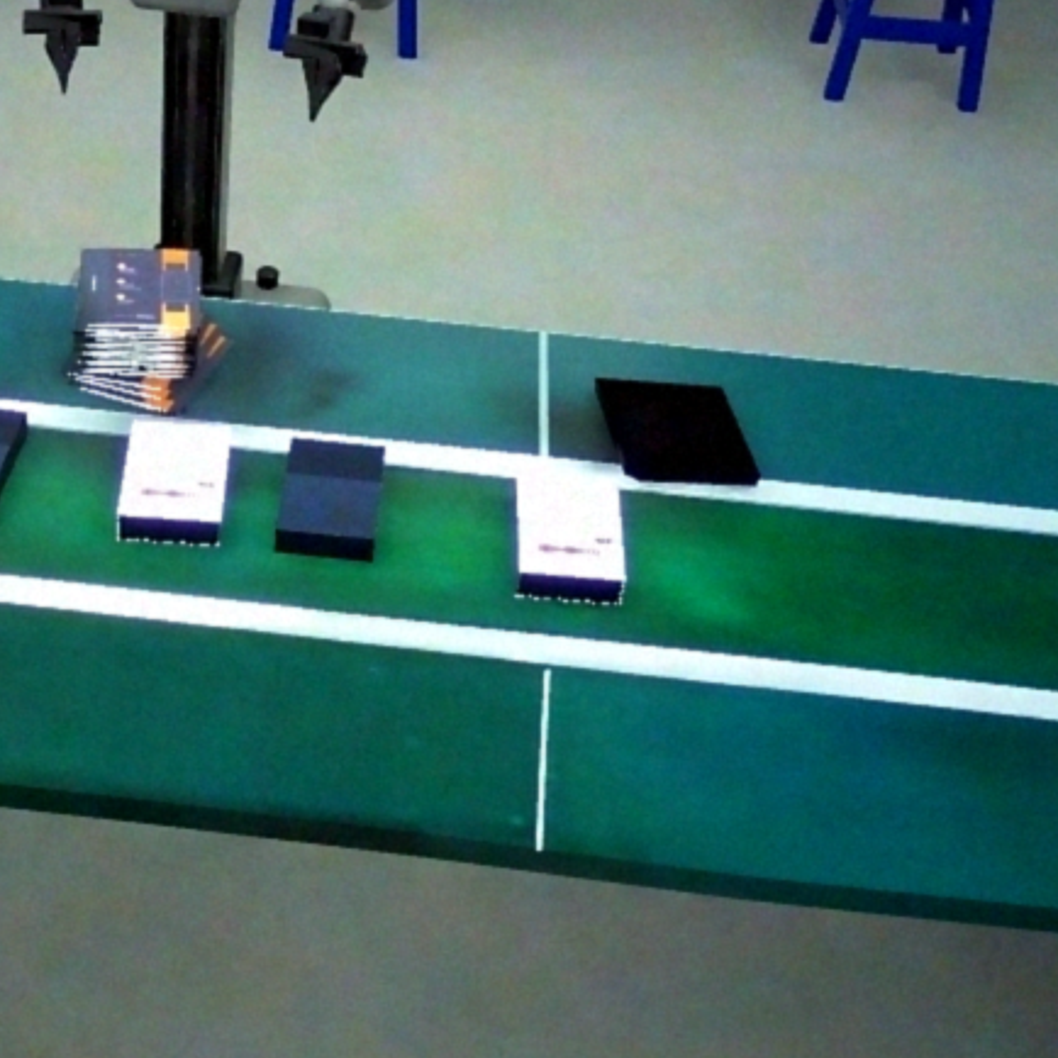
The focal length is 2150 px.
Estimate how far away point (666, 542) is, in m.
2.364
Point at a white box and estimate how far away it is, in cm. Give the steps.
Pixel: (569, 544)
Edge pixels: (514, 531), (618, 523)
Size in the image = sqrt((618 - 514)^2 + (531 - 523)^2) = 104 px
Real size: about 11.6 cm
Distance from the camera = focal length * real size / size in the image = 2150 * 11.6 / 104 = 239.8 cm
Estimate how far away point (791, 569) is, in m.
2.336
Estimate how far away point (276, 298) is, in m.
3.809
